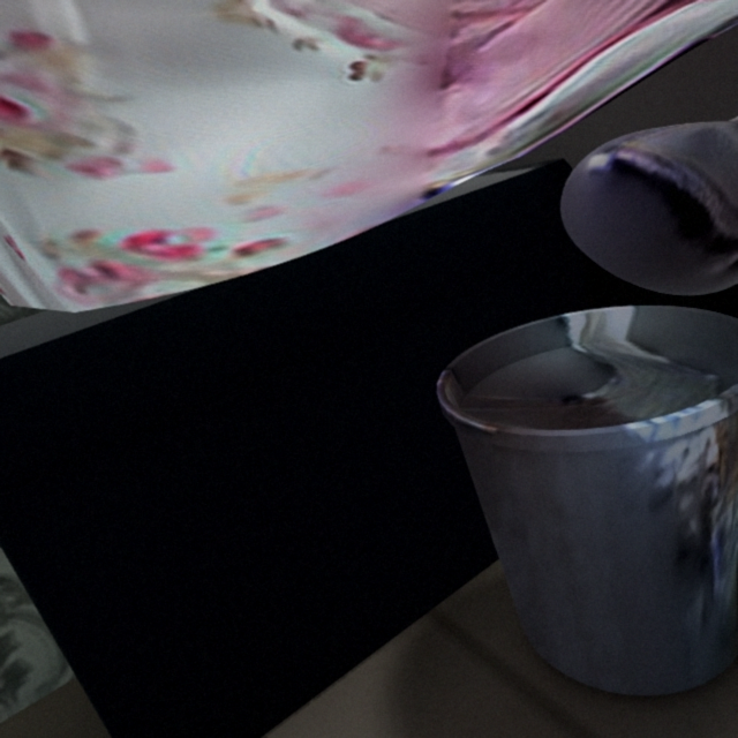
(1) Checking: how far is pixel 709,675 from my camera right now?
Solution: 45.9 cm
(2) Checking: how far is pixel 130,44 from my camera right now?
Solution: 37.6 cm
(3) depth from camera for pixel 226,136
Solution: 38.4 cm
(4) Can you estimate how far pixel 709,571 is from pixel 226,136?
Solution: 44.9 cm
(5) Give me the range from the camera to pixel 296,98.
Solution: 38.6 cm
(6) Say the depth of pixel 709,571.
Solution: 41.6 cm
